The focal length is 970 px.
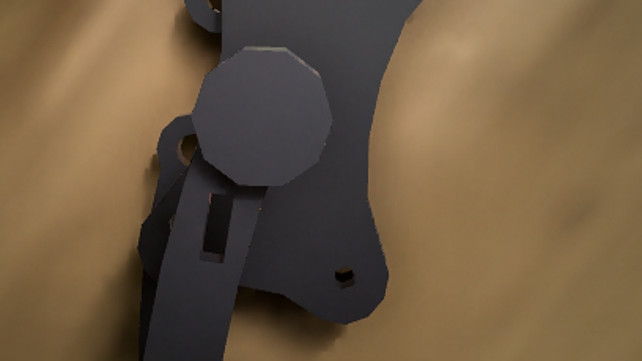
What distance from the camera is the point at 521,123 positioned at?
4.62 inches

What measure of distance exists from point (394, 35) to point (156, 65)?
30 mm

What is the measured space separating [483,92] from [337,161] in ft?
0.071

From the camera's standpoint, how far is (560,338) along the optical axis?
0.399 ft

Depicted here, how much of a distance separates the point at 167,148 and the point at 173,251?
0.109 ft

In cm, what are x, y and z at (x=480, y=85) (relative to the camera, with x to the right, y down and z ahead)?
(1.9, -1.1, 11.6)

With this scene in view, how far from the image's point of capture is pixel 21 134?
0.387 ft

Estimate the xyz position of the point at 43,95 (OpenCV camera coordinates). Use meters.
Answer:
(-0.034, -0.010, 0.117)

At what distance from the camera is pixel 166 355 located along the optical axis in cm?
8.1

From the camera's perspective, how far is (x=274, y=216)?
4.28 inches

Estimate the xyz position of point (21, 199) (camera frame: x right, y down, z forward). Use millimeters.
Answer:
(-38, 2, 119)

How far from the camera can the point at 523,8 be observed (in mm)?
115

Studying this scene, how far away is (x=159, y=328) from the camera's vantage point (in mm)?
81

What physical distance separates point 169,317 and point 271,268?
0.099 ft

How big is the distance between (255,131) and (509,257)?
54 mm

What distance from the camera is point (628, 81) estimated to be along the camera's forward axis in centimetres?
11.6

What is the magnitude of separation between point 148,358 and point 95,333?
0.044m

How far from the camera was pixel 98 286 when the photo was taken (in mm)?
121
